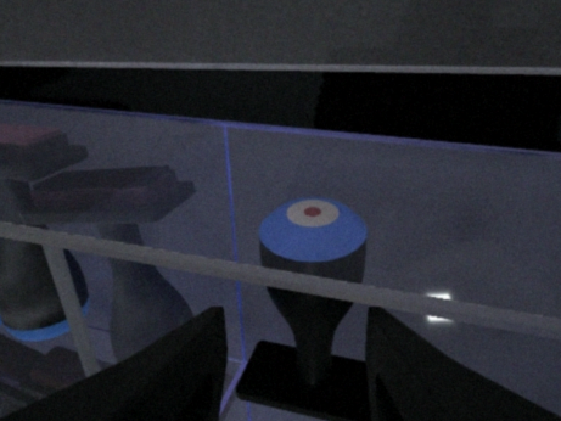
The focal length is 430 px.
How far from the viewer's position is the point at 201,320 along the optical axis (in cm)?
8.5

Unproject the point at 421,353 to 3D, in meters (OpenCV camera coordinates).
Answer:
(0.021, 0.022, 0.064)

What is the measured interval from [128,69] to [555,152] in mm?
95

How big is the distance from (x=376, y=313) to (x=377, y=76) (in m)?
0.05

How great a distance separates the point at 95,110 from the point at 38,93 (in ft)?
0.07

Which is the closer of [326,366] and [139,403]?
[139,403]

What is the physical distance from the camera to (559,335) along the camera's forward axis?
3.9 cm

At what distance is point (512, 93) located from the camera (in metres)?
0.08

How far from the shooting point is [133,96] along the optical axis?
108 mm

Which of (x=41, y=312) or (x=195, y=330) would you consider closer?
(x=195, y=330)

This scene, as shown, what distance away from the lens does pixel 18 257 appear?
4.68 inches

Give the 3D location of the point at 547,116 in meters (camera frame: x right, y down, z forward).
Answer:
(0.051, -0.018, 0.080)

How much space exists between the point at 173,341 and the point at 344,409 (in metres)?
0.06

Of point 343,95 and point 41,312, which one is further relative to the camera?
point 41,312

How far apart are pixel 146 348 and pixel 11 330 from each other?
7.8 centimetres

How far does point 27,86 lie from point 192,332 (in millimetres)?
84

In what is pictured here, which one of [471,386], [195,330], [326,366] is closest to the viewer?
[471,386]

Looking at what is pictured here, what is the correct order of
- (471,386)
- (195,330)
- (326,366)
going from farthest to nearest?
(326,366) → (195,330) → (471,386)

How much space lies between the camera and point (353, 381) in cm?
11.4

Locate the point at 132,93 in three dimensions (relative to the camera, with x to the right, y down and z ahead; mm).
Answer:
(-36, -29, 108)

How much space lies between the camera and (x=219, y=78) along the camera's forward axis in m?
0.10

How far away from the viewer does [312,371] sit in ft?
0.35

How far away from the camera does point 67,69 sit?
0.364 feet
